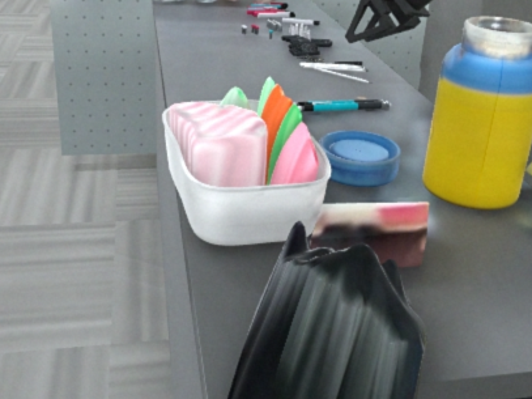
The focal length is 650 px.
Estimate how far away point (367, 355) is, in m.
0.41
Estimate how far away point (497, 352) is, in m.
0.47
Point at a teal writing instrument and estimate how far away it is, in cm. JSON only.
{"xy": [313, 107], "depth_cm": 89.9}
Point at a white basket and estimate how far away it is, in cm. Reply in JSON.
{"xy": [267, 221], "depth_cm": 56.7}
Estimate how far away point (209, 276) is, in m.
0.54
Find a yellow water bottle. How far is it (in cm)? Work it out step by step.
Position in the image: (502, 100)
Edge pixels: (487, 210), (520, 20)
Size in pixels = √((520 - 487)² + (210 - 20)²) = 193 px
True size ≈ 19.6 cm
Depth = focal length × true size / size in pixels = 650 × 19.6 / 193 = 66.0 cm
